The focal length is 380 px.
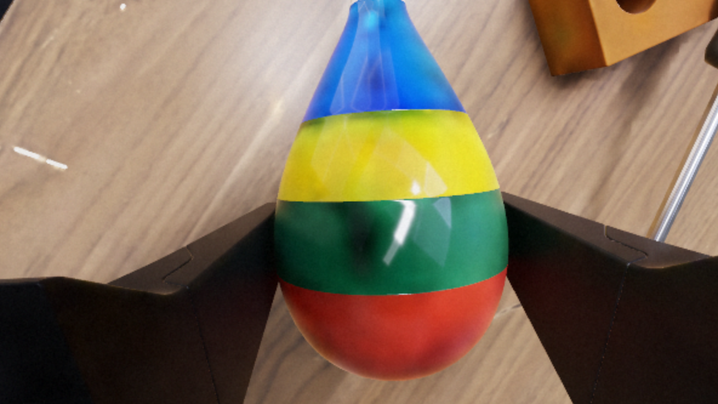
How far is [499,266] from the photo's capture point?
0.083 m

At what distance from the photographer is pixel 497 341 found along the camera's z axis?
21.6 cm

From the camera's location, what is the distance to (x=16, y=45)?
158 mm

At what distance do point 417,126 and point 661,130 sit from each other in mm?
197

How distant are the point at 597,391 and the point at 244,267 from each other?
0.071 metres

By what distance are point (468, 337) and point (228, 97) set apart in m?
0.143

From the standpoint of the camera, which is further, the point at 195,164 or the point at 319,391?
the point at 319,391

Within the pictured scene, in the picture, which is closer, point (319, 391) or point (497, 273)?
point (497, 273)

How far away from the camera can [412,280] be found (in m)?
0.073

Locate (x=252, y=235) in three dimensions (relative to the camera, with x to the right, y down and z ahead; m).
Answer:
(-0.023, 0.007, 0.084)

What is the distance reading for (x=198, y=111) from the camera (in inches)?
6.75

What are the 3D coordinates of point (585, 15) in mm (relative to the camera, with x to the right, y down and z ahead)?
(92, -76, 149)

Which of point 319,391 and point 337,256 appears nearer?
point 337,256

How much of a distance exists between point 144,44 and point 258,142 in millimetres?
62

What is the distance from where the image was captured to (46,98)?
0.536ft

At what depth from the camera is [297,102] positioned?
0.176 metres

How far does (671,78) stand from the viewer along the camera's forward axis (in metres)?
0.195
